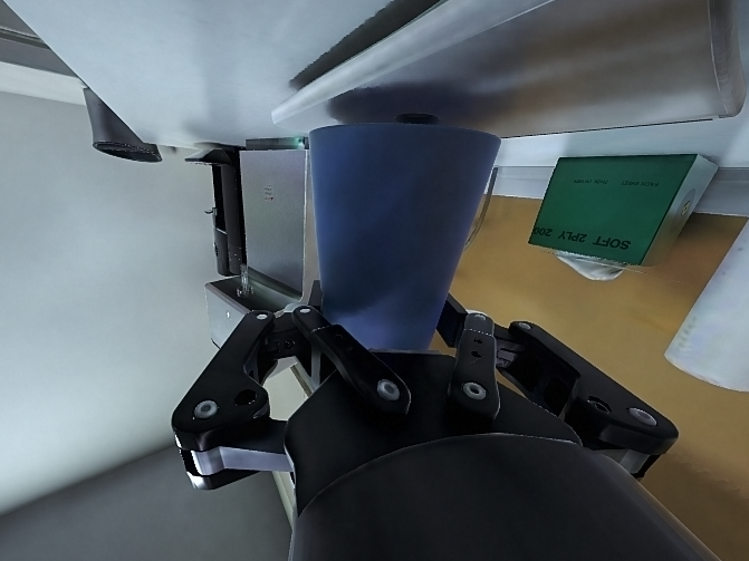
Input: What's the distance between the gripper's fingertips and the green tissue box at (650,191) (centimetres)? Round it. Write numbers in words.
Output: Thirty-three centimetres.
